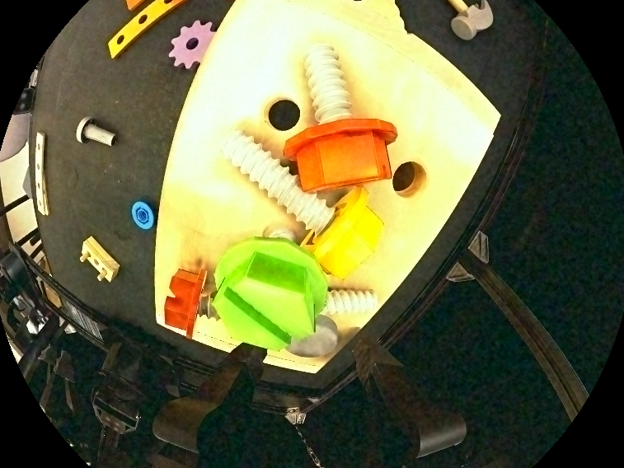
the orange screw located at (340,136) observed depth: 2.0in.
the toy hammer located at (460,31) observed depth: 4.8in.
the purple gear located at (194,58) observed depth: 5.4in.
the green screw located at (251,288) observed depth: 1.8in.
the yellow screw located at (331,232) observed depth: 2.3in.
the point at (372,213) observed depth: 2.8in.
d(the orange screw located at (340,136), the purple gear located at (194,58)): 7.8in.
